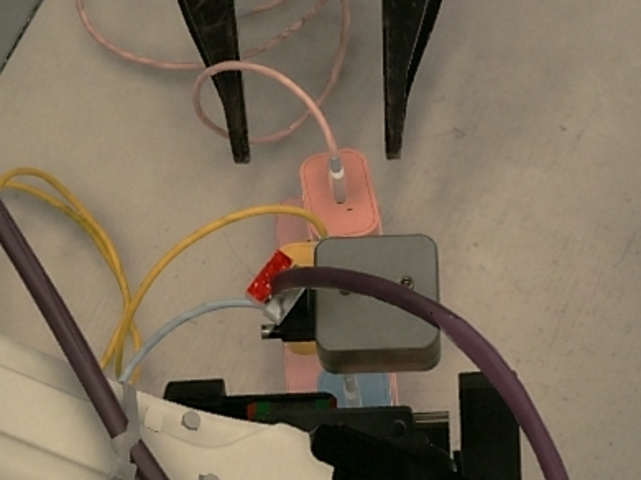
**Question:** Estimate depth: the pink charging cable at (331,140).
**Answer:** Maybe 1.136 metres.

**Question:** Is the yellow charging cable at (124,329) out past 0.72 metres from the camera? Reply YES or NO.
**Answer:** YES

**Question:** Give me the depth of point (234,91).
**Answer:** It's 1.176 metres away.

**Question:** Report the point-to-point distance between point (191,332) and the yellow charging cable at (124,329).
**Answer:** They're about 0.100 metres apart.

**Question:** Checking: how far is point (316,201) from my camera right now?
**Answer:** 1.161 metres.

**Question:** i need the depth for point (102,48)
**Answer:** About 1.298 metres from the camera.

